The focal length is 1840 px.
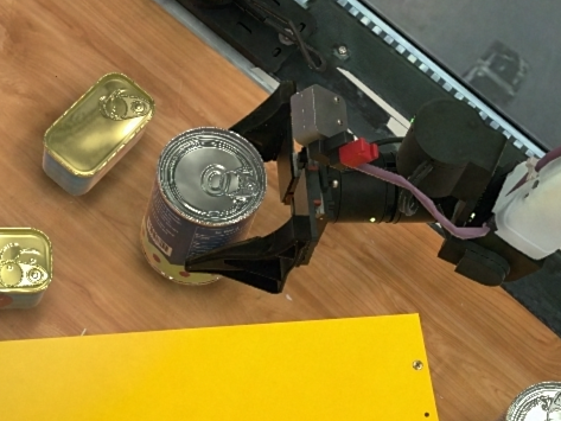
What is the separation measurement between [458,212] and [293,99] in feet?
0.572

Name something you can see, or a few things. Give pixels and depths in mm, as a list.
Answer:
- blue soup can [223,191]: 1414 mm

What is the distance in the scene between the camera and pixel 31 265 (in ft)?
4.689

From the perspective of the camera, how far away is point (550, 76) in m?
1.666

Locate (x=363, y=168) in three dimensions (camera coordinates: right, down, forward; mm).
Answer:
(61, -30, 1343)

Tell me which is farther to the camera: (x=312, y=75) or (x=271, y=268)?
(x=312, y=75)

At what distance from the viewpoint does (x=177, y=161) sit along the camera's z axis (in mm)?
1420

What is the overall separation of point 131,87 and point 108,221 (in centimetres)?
11.2

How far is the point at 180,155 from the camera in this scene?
1.423 m

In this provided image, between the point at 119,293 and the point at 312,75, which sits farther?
the point at 312,75

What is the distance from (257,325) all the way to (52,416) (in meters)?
0.139

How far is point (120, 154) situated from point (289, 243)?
0.689 ft

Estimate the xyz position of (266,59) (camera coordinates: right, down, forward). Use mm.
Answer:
(-12, -130, 1592)

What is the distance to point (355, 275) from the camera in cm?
154.3

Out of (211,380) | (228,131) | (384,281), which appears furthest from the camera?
(384,281)

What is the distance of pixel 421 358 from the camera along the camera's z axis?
1139 millimetres

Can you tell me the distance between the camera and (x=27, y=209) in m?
1.502

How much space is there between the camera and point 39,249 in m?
1.439
